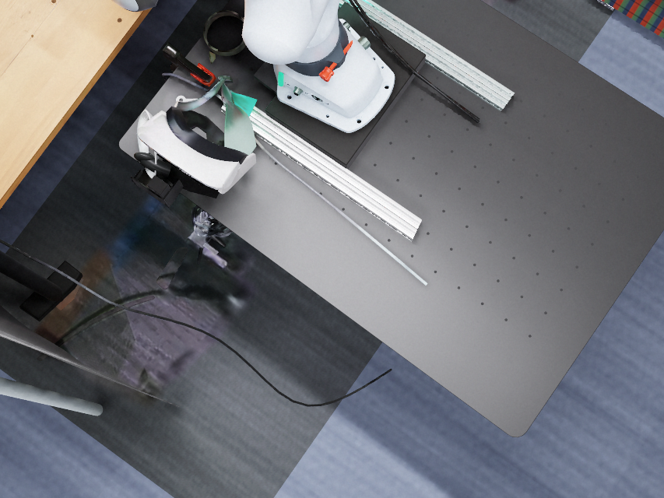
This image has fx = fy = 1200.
Q: Could you tell me how far apart the tape roll at column 223, row 53 and the white headset at column 211, row 157 really are, in metres?
A: The straight-line distance between the tape roll at column 223, row 53 and the white headset at column 211, row 157 is 0.28 m.
Q: Looking at this photo, what's the depth of the spot at pixel column 25, row 414, in metres?
A: Seen from the camera, the spot at pixel column 25, row 414 lies at a depth of 2.95 m.
Q: Along the viewing direction, how far away is the tape roll at column 223, row 53, in metres?
A: The tape roll at column 223, row 53 appears at a camera distance of 2.20 m.
Q: distance from camera to the spot at pixel column 407, row 483, in metres?
A: The spot at pixel column 407, row 483 has a depth from the camera of 2.89 m.
Q: What's the depth of the white headset at column 211, row 157 in this frame, in metres?
A: The distance from the camera to the white headset at column 211, row 157 comes out to 2.02 m.
